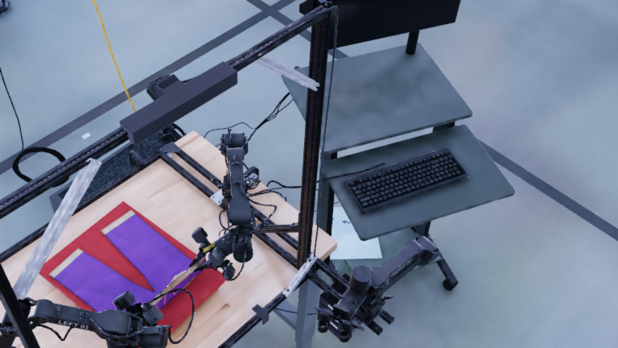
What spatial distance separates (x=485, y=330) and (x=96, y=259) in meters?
1.791

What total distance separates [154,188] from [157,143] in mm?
585

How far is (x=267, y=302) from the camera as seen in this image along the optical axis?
2.321 meters

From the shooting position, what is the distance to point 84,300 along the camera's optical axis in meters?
2.198

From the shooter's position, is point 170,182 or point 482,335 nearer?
point 170,182

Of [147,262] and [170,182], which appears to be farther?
[170,182]

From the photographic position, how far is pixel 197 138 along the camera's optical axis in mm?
2772

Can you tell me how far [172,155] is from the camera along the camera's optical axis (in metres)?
2.711

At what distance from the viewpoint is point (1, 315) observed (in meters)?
2.239

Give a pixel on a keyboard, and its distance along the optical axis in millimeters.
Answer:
(397, 186), 2578 millimeters

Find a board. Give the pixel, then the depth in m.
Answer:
(95, 244), 2.339 m

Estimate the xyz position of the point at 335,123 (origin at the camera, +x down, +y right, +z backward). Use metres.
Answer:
(-0.185, 0.099, -2.672)

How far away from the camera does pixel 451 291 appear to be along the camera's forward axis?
336.4 cm

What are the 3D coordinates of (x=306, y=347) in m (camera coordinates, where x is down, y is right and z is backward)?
(0.729, -0.012, -3.050)

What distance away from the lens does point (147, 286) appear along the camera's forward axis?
2249mm

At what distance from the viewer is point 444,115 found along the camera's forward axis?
273.2 cm

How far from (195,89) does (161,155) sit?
1345 millimetres

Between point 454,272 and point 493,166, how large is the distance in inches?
34.93

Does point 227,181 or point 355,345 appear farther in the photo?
point 355,345
